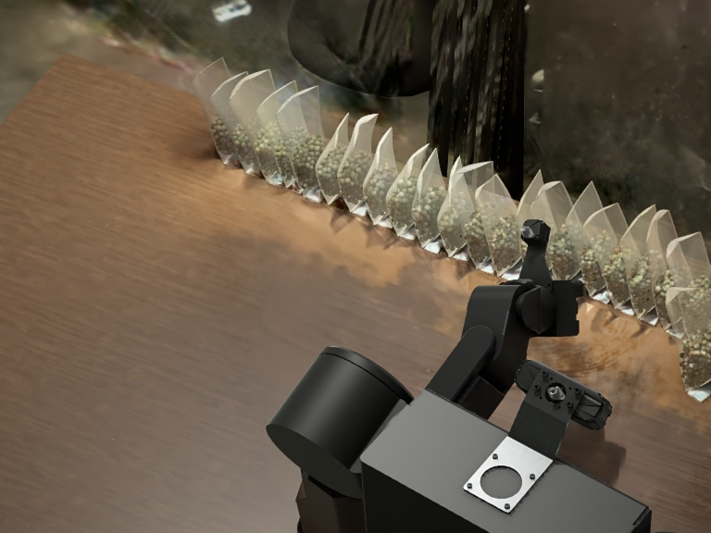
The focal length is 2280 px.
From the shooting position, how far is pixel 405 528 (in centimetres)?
221.0

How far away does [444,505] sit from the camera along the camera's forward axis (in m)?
2.138

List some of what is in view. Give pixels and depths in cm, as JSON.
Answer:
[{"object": "filled bean bag", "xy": [293, 129], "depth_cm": 308.1}]

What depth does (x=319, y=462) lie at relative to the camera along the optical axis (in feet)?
7.427

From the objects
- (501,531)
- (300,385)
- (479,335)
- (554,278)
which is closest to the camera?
(501,531)

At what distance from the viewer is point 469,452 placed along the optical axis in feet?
7.152

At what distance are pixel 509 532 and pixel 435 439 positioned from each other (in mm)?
131

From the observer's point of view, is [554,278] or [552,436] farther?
[554,278]

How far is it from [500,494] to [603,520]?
0.100m

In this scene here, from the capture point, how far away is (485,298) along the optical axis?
2629 mm

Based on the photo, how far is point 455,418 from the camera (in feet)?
7.247

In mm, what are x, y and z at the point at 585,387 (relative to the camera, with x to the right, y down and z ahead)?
(218, 115, 2164)

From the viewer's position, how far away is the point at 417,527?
2194mm

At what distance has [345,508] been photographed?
237.1 cm

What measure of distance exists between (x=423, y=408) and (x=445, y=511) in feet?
0.402

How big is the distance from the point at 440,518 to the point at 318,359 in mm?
227

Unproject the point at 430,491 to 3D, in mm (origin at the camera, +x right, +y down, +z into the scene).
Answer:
(70, 213, 2150)

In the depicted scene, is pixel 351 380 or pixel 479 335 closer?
pixel 351 380
